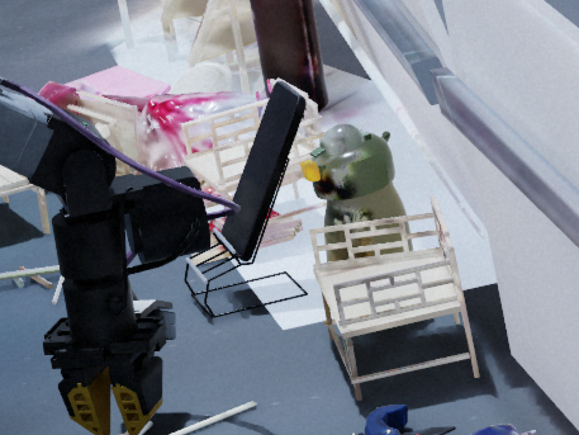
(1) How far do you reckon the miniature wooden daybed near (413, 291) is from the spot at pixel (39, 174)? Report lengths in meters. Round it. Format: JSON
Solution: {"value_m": 0.4}
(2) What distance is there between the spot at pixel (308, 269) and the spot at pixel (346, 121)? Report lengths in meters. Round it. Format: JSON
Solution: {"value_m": 0.5}
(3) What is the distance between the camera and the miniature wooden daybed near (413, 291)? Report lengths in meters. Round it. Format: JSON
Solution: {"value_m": 3.4}
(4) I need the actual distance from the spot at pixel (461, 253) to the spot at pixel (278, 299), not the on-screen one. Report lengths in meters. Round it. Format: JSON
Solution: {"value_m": 0.2}
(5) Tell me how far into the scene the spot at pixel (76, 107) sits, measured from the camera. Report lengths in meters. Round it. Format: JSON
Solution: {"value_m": 4.0}
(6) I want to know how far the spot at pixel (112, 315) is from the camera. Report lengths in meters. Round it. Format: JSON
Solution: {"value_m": 3.3}
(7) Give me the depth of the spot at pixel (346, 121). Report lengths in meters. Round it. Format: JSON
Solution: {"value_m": 4.1}
